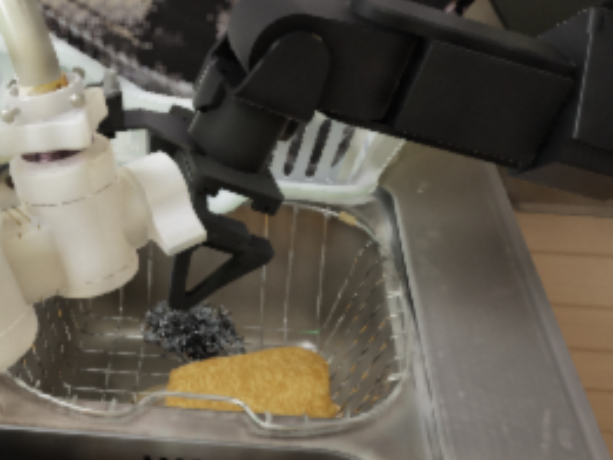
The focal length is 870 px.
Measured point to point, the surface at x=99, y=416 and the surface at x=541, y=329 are 341 millimetres apart.
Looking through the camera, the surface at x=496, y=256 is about 758 millimetres away.
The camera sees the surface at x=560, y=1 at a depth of 1264 millimetres.
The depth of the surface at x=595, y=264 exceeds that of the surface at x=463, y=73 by 433 millimetres.
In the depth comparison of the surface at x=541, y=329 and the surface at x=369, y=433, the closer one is the surface at x=369, y=433.
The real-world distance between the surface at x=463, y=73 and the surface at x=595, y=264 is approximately 503 millimetres.
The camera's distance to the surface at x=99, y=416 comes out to 561 millimetres.
